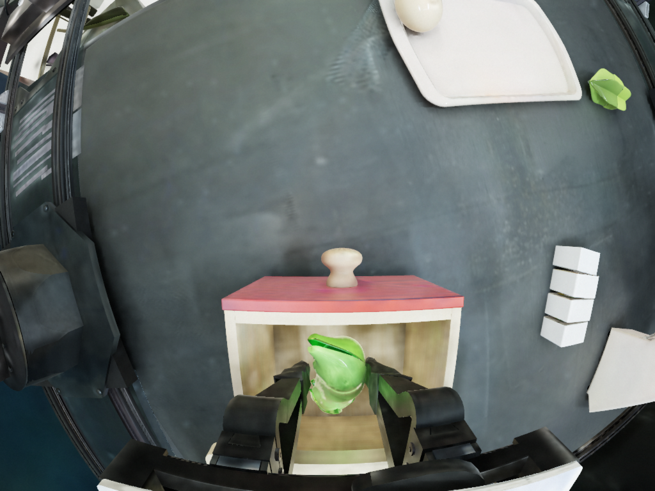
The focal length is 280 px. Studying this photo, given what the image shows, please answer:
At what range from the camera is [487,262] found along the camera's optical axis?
218 mm

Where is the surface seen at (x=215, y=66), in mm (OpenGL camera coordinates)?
(-102, 163, -210)

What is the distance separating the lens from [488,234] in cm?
21.7

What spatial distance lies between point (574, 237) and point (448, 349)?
0.732ft

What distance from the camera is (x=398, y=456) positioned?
0.10 m

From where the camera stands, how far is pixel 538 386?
226 mm

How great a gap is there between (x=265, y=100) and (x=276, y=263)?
0.443ft

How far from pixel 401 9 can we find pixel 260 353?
0.29 meters

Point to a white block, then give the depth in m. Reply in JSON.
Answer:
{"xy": [557, 301], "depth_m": 0.203}

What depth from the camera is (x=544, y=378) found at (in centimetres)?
22.5

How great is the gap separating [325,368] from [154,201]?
0.667 feet

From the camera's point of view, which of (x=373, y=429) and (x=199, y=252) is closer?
(x=373, y=429)

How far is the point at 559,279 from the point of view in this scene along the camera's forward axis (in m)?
0.20

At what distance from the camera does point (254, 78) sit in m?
0.21

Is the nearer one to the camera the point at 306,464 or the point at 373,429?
the point at 306,464

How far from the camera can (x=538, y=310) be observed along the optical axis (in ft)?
0.72

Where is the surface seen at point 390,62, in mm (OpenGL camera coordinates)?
(55, 160, -209)

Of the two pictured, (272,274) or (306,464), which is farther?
(272,274)
